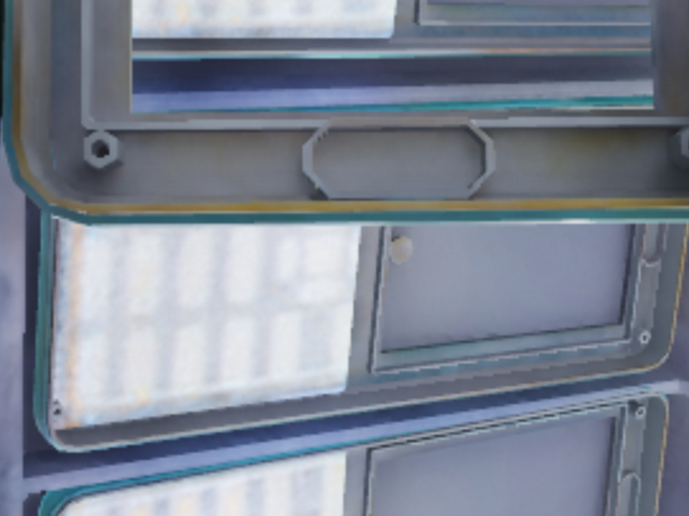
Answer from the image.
Operator: What's the depth of the spot at (476, 285) in this frame?
(1) 56.6 cm
(2) 28.0 cm
Robot: (2)
Operator: How far does the spot at (525, 123) lie from the point of view of this shot?
(1) 17.8 cm
(2) 10.7 cm
Robot: (2)
Operator: Of the spot at (471, 369) and the spot at (59, 72), which one is farther from the camera?
(1) the spot at (59, 72)
(2) the spot at (471, 369)
Robot: (2)
Operator: What is the distance between the spot at (476, 285) and the spot at (202, 181), measured point to point?
(1) 37.5 cm
(2) 17.7 cm
(3) 79.5 cm
Robot: (2)
